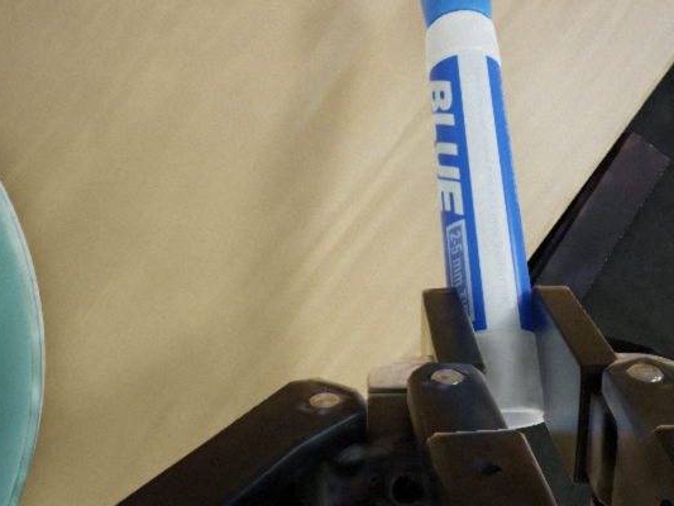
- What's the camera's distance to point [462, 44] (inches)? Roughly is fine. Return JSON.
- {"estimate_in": 7}
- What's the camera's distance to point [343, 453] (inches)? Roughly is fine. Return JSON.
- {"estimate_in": 5}
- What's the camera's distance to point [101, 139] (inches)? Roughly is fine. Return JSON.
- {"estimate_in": 9}
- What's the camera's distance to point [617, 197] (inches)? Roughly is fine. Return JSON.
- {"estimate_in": 41}
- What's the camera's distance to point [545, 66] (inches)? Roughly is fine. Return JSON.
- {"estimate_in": 10}
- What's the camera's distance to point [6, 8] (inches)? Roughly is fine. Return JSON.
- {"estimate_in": 9}
